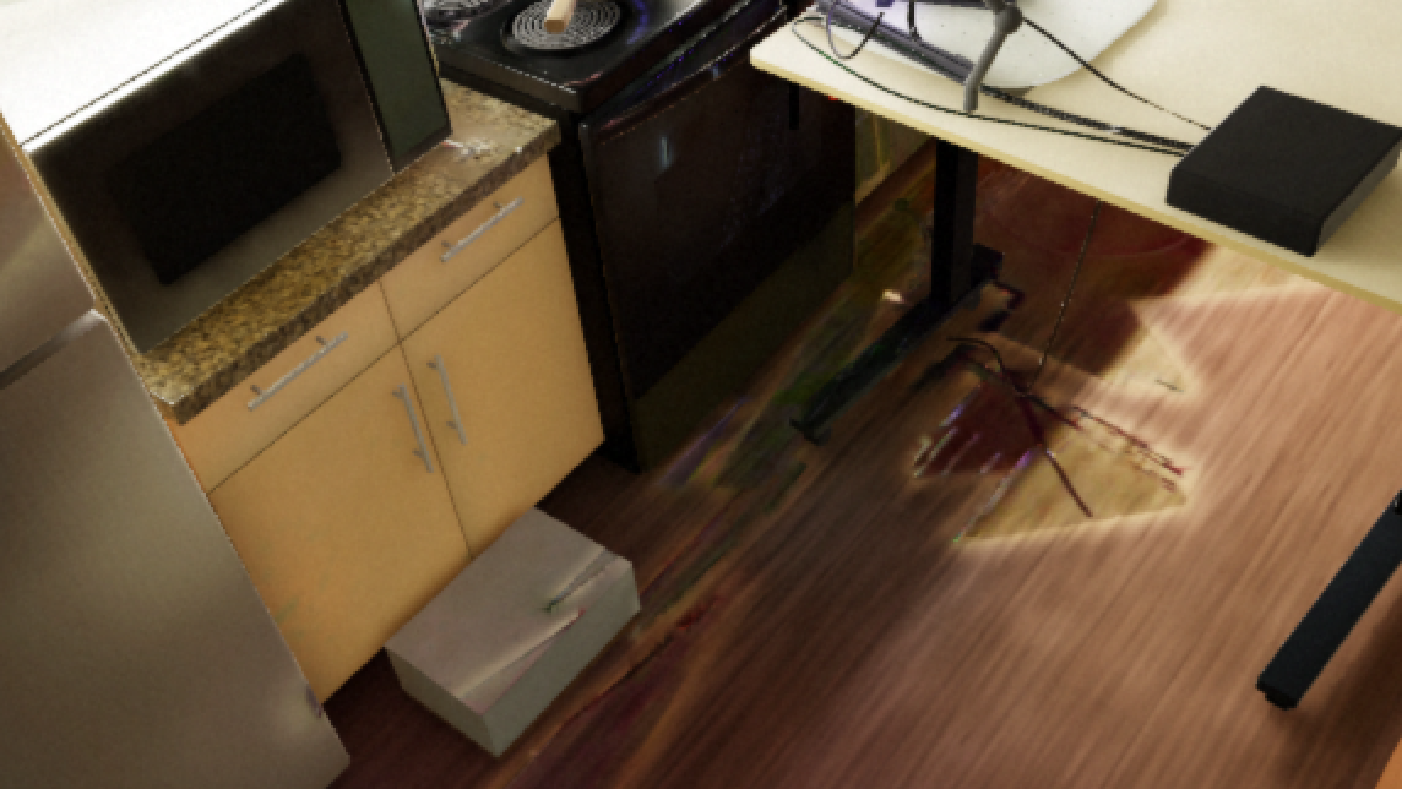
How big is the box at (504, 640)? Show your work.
True size ≈ 41.5 cm
Edges: (433, 712), (600, 545)
Apparent size = √((600 - 433)² + (712 - 545)²) = 236 px
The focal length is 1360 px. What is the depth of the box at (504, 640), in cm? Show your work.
Distance from the camera = focal length · true size / apparent size = 1360 · 41.5 / 236 = 239.2 cm
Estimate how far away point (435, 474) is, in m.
2.339
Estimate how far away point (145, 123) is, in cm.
171.8
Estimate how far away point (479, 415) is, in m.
2.368
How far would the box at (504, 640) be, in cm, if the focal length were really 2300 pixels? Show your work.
Distance from the camera = focal length · true size / apparent size = 2300 · 41.5 / 236 = 404.4 cm
